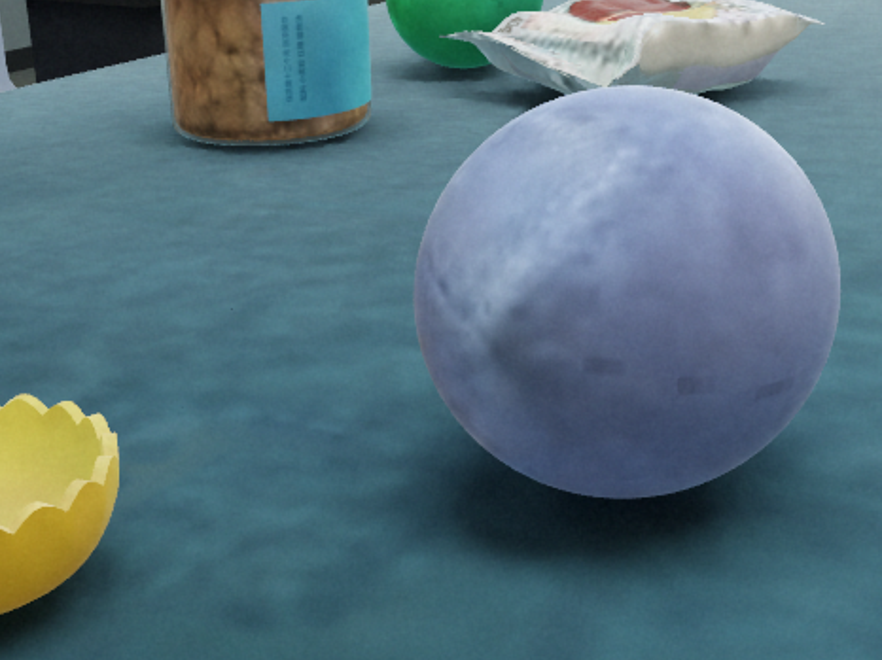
Estimate how far from the lens the purple ball seen at column 652, row 341 is. Use cm. The range from the camera to the purple ball seen at column 652, row 341 is 18.7 centimetres.
What's the z-distance of the clear jar seen at column 281, row 53 from the camera? Use cm. From the viewpoint of this photo, the clear jar seen at column 281, row 53 is 44.8 centimetres away.
narrower than 10 centimetres, the purple ball seen at column 652, row 341? Yes or no? Yes
